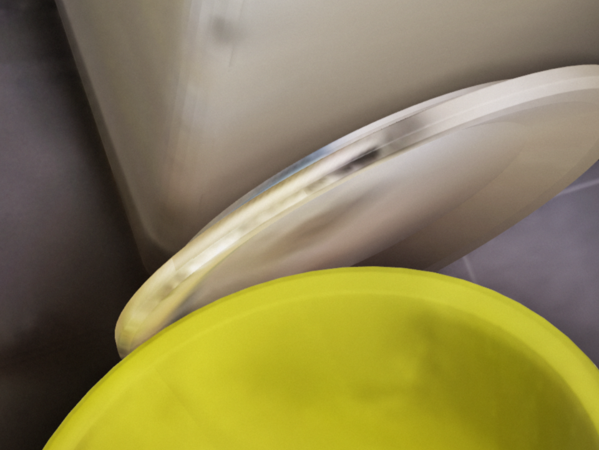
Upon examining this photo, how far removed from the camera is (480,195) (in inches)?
53.29

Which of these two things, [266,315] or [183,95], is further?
[266,315]

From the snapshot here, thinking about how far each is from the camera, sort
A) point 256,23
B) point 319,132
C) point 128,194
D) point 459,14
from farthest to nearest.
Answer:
point 128,194, point 319,132, point 459,14, point 256,23

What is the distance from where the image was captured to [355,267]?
1.211m

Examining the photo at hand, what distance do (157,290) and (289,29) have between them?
17.9 centimetres

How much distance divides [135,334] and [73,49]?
0.281 meters

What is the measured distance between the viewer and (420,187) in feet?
4.168

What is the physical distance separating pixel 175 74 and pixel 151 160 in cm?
14.9

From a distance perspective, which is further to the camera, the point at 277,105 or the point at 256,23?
the point at 277,105

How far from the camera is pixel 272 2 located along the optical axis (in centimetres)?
101.9

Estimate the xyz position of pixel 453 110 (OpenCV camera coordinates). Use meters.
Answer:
(0.076, -0.056, 1.127)

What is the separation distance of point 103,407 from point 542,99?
11.12 inches

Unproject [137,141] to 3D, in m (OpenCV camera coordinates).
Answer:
(-0.091, -0.047, 1.289)

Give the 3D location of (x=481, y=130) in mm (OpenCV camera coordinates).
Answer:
(97, -50, 1221)

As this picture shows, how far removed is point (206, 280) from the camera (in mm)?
1225

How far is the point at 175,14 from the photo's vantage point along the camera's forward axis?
42.32 inches

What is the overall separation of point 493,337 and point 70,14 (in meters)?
0.380

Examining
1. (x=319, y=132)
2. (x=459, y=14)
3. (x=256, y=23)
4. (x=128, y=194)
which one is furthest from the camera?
(x=128, y=194)

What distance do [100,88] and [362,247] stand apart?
0.184 metres

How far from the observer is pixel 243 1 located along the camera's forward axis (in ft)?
3.312

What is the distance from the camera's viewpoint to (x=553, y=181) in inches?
53.42

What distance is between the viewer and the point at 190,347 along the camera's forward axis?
1.220 metres
